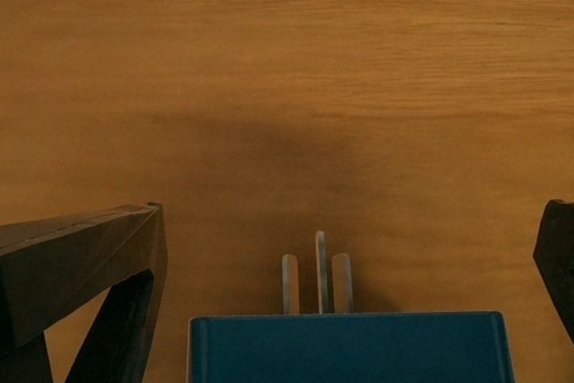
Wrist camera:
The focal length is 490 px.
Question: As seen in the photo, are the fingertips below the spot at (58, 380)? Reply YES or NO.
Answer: NO

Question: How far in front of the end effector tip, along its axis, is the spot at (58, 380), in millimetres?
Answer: ~19 mm

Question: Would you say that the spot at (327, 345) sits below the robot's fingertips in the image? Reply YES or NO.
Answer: YES

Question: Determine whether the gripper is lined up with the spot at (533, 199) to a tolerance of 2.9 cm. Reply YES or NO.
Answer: NO

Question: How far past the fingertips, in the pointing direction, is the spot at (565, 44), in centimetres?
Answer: ~9.6 cm

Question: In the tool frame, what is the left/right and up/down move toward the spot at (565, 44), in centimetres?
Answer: 9.2 cm to the right / 2.5 cm up

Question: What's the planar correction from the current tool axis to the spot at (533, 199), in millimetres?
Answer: 70 mm to the right / 19 mm down

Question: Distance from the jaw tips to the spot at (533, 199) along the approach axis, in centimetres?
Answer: ~5.6 cm

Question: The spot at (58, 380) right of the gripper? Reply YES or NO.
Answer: NO

